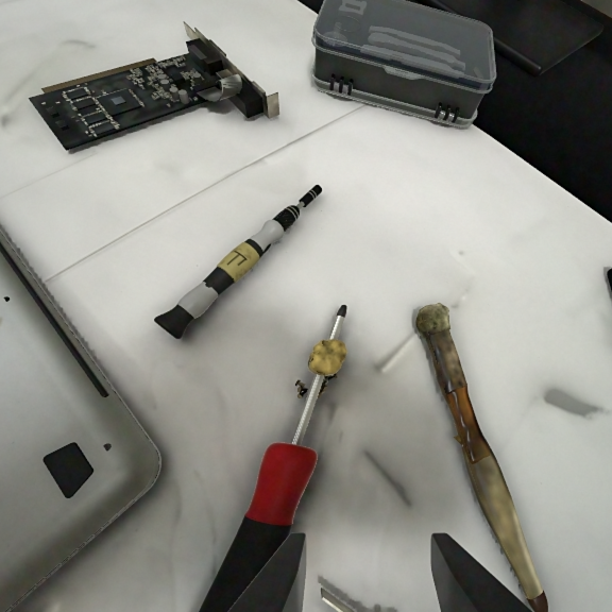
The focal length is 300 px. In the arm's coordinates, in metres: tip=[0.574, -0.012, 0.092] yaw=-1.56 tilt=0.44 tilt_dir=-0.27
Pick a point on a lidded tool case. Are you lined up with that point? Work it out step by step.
Lidded tool case: pixel (358, 66)
Spot straight below the gripper: (336, 498)
Gap right in the image ≈ 0.012 m
Gap up in the image ≈ 0.318 m
Image right, in the arm's axes = (cos(yaw), sin(yaw)) = (cos(-1.56), sin(-1.56)) = (0.011, -1.000)
Image up, in the arm's axes = (-sin(yaw), cos(yaw)) = (1.000, 0.011)
Move = gap right × image right + gap up × image up = 0.012 × (0.011, -1.000) + 0.318 × (1.000, 0.011) = (0.318, -0.009) m
New position = tip + move = (0.574, -0.012) + (0.318, -0.009) = (0.892, -0.021) m
Length of the move = √(0.318² + (-0.009)²) = 0.318 m
Lined up (within 0.02 m)? 0.318 ≥ 0.02, so no
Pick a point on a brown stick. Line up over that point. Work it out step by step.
Brown stick: pixel (493, 478)
Spot straight below the gripper: (336, 498)
Gap right in the image ≈ 0.081 m
Gap up in the image ≈ 0.009 m
Image right, in the arm's axes = (cos(yaw), sin(yaw)) = (cos(-1.56), sin(-1.56)) = (0.011, -1.000)
Image up, in the arm's axes = (-sin(yaw), cos(yaw)) = (1.000, 0.011)
Move = gap right × image right + gap up × image up = 0.081 × (0.011, -1.000) + 0.009 × (1.000, 0.011) = (0.010, -0.081) m
New position = tip + move = (0.574, -0.012) + (0.010, -0.081) = (0.584, -0.093) m
Length of the move = √(0.010² + (-0.081)²) = 0.082 m
Lined up before the move (within 0.02 m)? 0.082 ≥ 0.02, so no
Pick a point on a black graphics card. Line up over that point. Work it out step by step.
Black graphics card: pixel (80, 107)
Spot straight below the gripper: (336, 498)
Gap right in the image ≈ -0.196 m
Gap up in the image ≈ 0.254 m
Image right, in the arm's axes = (cos(yaw), sin(yaw)) = (cos(-1.56), sin(-1.56)) = (0.011, -1.000)
Image up, in the arm's axes = (-sin(yaw), cos(yaw)) = (1.000, 0.011)
Move = gap right × image right + gap up × image up = -0.196 × (0.011, -1.000) + 0.254 × (1.000, 0.011) = (0.252, 0.199) m
New position = tip + move = (0.574, -0.012) + (0.252, 0.199) = (0.826, 0.187) m
Length of the move = √(0.252² + 0.199²) = 0.321 m
Lined up before the move (within 0.02 m)? 0.321 ≥ 0.02, so no
